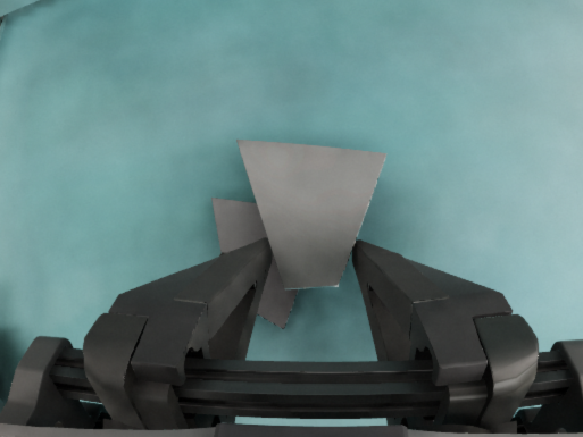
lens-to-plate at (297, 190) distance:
16.9 centimetres
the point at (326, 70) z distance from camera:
23.0 centimetres
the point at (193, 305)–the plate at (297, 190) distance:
8.5 centimetres
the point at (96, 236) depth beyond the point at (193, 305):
11.3 centimetres
